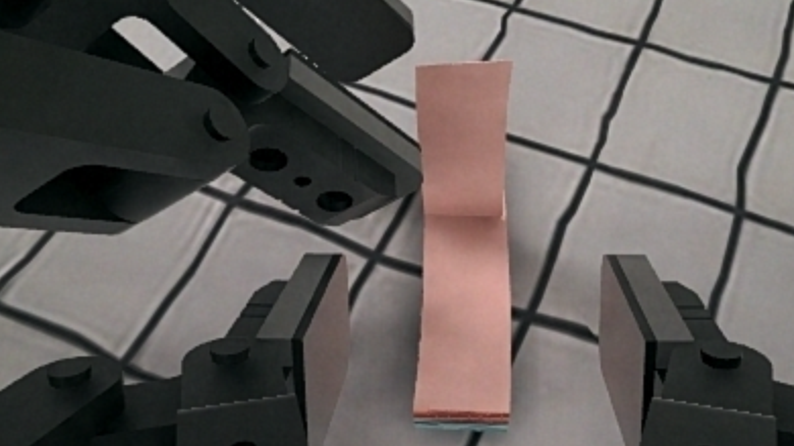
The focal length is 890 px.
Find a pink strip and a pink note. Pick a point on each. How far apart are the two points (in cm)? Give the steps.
Pink strip: pixel (465, 273), depth ≈ 20.1 cm
Pink note: pixel (465, 180), depth ≈ 20.1 cm
Difference in the image plane ≈ 2.1 cm
Depth difference = 20.1 - 20.1 = 0.0 cm
Total distance = sqrt(difference in the image plane^2 + depth difference^2) = sqrt(2.1^2 + 0.0^2) = 2.1 cm
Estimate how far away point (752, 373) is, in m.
0.106
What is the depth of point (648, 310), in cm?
12.7
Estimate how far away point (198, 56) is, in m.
0.126
